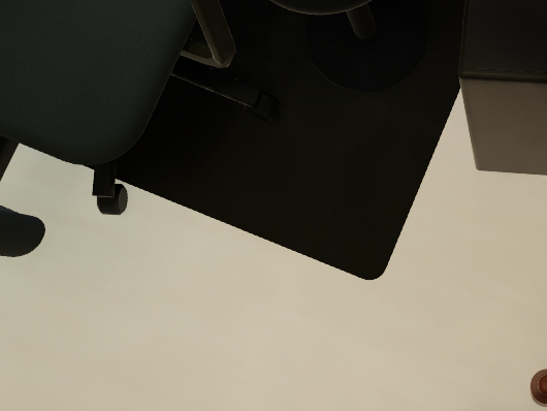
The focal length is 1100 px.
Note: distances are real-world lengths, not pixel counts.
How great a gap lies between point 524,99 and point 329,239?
551 millimetres

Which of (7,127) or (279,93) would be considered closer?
(7,127)

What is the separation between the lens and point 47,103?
158.1cm

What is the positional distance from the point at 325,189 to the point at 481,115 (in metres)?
0.443

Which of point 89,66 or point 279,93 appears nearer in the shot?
point 89,66

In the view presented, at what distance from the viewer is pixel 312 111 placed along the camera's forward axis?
194.7 centimetres

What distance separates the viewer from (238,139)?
196.6 centimetres

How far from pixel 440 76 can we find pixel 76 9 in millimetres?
655

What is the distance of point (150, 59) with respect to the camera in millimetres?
1564

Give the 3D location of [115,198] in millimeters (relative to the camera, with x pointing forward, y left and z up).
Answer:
(1935, 275, 12)

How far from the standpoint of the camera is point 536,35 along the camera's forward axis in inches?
53.80

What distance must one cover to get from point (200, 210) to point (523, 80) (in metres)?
0.757

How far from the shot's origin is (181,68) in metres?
1.904

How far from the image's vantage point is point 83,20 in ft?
5.240

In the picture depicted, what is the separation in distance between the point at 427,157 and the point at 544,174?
20.2 centimetres

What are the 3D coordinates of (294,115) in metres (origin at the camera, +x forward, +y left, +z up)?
(1.952, -0.038, 0.161)

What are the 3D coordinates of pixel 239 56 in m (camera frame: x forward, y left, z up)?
(2.000, 0.061, 0.272)

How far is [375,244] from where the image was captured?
187.1 cm

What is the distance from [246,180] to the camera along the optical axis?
1.947 m

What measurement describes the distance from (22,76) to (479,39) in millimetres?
660
